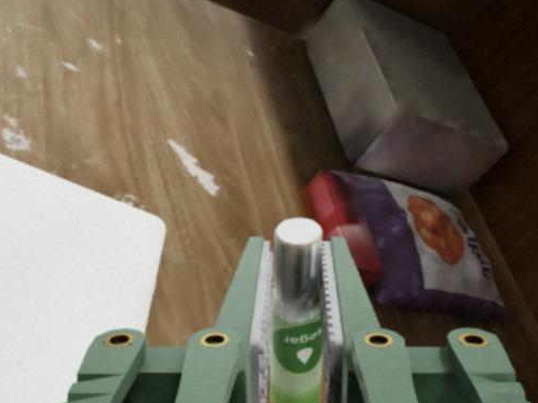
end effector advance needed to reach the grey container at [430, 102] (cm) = 39
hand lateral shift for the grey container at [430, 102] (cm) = right by 12
